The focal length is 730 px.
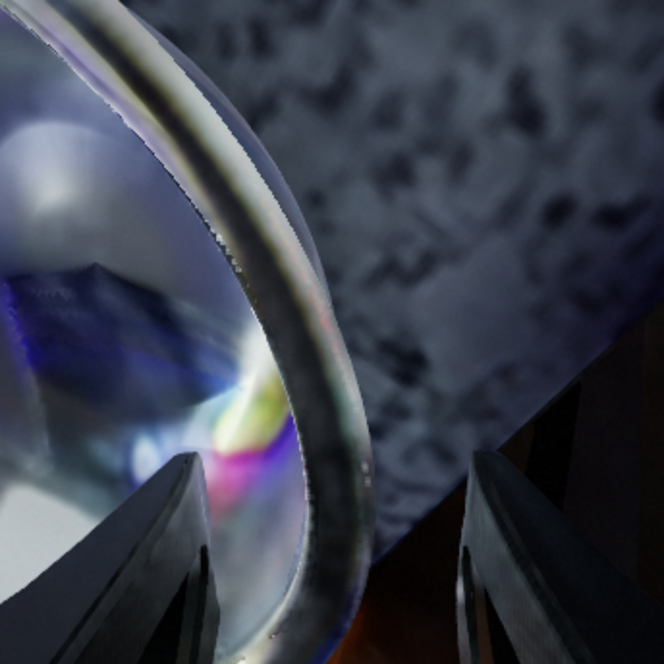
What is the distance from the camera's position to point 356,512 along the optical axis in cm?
8.6

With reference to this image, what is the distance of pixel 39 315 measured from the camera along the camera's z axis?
0.527 feet

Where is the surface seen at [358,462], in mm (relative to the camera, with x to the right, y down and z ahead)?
(3, 14, 82)

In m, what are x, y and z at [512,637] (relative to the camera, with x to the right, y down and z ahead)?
(0.017, 0.029, 0.069)

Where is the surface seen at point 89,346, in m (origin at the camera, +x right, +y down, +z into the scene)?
(-0.052, 0.003, 0.160)

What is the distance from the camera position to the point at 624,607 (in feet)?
0.198

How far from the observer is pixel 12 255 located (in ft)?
0.506

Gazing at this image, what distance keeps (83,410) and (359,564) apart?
0.099 m

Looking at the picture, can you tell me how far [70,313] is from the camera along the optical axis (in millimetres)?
157

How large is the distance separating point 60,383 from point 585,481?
0.271 m

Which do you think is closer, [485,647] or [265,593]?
[485,647]

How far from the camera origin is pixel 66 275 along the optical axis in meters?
0.151

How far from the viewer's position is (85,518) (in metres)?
0.164

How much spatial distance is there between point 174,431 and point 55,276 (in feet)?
0.135

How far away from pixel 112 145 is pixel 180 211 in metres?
0.016

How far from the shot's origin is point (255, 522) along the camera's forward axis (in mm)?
140

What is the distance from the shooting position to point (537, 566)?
67 millimetres

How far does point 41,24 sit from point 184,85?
0.015 metres

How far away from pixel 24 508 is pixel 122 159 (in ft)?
0.277
